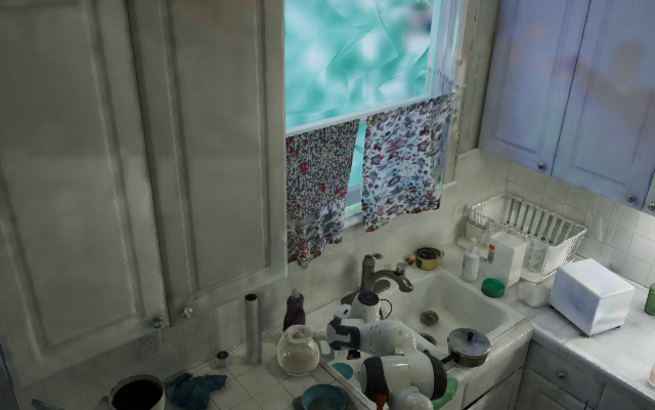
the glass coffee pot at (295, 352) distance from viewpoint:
199 cm.
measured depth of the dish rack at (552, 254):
255 cm.
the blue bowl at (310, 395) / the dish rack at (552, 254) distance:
129 cm.
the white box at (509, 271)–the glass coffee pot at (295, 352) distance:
106 cm.
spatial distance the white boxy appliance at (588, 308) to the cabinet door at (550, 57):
99 cm.
